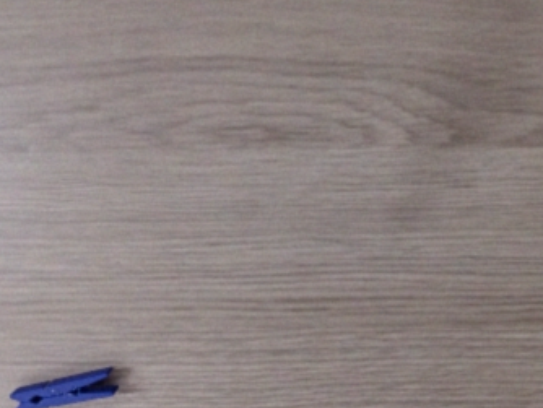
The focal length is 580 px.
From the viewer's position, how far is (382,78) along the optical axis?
0.759ft

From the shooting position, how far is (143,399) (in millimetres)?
253

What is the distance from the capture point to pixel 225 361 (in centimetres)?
24.9

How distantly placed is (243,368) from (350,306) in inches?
2.14

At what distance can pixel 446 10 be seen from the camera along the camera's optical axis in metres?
0.227

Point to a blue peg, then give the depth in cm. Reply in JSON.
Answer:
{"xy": [47, 395], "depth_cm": 24.6}

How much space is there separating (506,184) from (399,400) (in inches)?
4.04

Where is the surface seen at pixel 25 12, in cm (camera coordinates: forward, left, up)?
(23.8, 9.7, 7.5)

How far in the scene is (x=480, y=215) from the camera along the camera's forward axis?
0.235 metres

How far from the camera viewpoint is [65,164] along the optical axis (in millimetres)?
243

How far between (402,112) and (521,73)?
0.048 meters

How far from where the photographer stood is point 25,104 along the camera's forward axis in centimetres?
24.2

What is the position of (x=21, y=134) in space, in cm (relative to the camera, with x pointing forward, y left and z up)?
(24.3, 10.2, 2.8)

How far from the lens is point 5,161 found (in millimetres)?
245

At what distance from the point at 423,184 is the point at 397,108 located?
0.106ft
